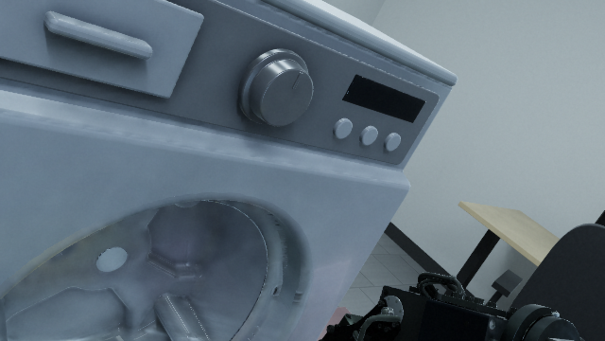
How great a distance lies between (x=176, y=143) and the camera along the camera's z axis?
0.305m

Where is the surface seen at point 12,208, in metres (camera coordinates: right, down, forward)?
(-0.140, 0.019, 0.267)

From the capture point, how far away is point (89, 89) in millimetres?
272

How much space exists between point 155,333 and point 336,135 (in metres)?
0.280

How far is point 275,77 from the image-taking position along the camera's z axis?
313 mm

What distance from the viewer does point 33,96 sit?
10.22 inches

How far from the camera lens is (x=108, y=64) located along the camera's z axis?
0.266 metres

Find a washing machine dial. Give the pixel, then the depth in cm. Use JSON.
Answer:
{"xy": [264, 92], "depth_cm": 31.4}

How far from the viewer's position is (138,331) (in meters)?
0.527

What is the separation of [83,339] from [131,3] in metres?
0.367

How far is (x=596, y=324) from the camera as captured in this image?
1.811 m

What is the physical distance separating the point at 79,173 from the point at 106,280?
0.220 meters

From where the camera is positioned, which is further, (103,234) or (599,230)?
(599,230)

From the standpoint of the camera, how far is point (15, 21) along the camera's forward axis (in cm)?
23.2

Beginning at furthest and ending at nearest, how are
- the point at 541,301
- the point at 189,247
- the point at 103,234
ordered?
the point at 541,301, the point at 189,247, the point at 103,234

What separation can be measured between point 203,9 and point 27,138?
0.106m

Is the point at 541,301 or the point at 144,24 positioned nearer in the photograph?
the point at 144,24

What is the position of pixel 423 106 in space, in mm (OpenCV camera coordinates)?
(97, -51, 442)
